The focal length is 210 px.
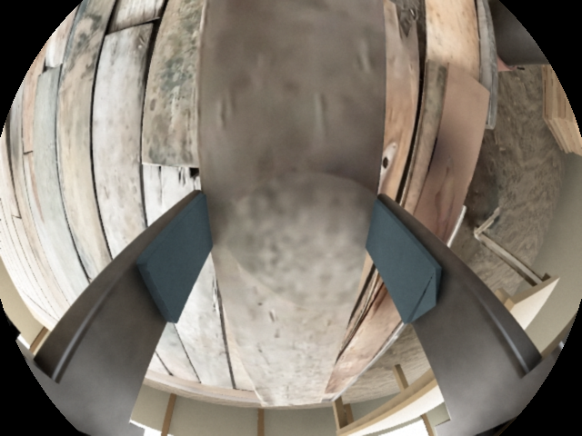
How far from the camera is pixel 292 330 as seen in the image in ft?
0.328

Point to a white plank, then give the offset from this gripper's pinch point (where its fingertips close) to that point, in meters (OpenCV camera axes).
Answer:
(129, 198), offset (-0.164, -0.020, 0.089)

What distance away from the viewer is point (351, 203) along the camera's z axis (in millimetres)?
72

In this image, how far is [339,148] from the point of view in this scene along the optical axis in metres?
0.064

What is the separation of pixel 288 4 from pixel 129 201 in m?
0.214

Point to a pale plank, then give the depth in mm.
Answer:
(66, 262), 192 mm

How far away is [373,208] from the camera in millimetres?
72

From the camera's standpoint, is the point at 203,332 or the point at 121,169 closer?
the point at 121,169

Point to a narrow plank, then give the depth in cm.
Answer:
[438,89], 13.1 cm

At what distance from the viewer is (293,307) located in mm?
93

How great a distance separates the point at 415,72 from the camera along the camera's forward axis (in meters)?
0.131

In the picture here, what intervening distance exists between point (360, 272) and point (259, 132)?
6.9 centimetres

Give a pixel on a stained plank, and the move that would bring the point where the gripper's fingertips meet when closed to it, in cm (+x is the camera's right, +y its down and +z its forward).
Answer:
(79, 203), offset (-25.5, -1.8, 7.9)

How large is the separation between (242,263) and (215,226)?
0.019 metres

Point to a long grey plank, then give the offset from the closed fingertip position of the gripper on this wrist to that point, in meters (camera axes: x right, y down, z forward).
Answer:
(285, 65), offset (-0.001, -0.048, -0.025)

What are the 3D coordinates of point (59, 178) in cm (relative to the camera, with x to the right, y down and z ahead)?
(-30.1, -5.1, 14.4)

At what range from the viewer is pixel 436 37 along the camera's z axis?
0.114 m

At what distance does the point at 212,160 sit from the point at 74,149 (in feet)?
0.766

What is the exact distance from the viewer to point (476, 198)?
3.981 ft

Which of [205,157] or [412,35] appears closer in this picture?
[205,157]

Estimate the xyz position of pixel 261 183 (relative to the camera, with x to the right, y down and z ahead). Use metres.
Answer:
(-0.010, -0.011, 0.069)

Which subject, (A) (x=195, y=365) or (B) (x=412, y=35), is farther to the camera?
(A) (x=195, y=365)
